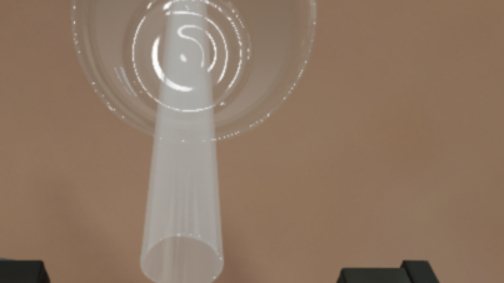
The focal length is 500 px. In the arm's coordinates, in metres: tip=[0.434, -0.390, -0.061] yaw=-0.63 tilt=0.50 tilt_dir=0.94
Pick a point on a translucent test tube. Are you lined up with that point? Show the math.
Translucent test tube: at (188, 139)
Where the gripper would land: (187, 239)
Gap right in the image ≈ 0.000 m
Gap up in the image ≈ 0.024 m
Image right, in the arm's axes = (cos(yaw), sin(yaw)) = (cos(-0.63), sin(-0.63)) = (0.808, -0.589)
Image up, in the arm's axes = (-sin(yaw), cos(yaw)) = (0.589, 0.808)
Move = gap right × image right + gap up × image up = 0.000 × (0.808, -0.589) + 0.024 × (0.589, 0.808) = (0.014, 0.019) m
New position = tip + move = (0.434, -0.390) + (0.014, 0.019) = (0.448, -0.371) m
Length of the move = √(0.014² + 0.019²) = 0.024 m
Lined up (within 0.02 m)? 0.024 ≥ 0.02, so no
